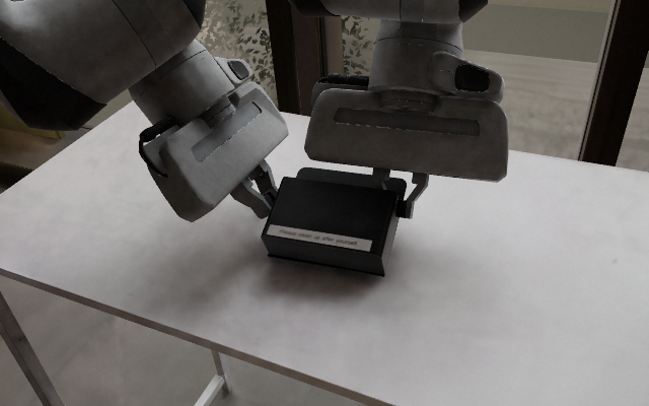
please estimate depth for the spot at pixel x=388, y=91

57.0 cm.

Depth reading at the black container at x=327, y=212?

Roughly 57.7 cm.

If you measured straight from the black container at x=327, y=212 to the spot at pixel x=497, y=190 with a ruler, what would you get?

~21.9 cm

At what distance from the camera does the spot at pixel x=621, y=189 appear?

Looks like 66.0 cm.

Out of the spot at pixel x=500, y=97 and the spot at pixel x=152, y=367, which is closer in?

Closer: the spot at pixel x=500, y=97

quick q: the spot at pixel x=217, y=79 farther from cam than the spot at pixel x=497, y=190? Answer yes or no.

No.

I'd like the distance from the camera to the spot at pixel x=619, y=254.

Maybe 58.0 cm.

